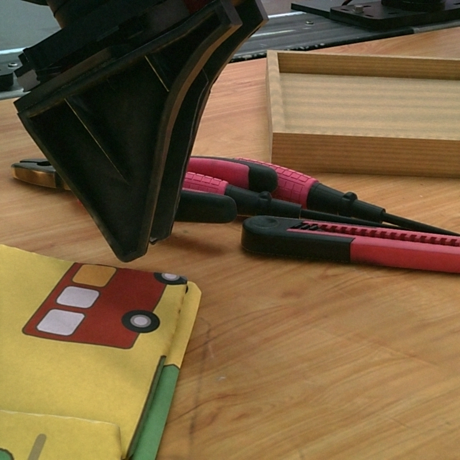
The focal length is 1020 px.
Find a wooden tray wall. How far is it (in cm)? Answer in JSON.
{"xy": [375, 154], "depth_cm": 63.2}
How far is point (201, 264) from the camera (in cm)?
50.3
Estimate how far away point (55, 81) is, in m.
0.418
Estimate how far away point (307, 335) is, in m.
0.440
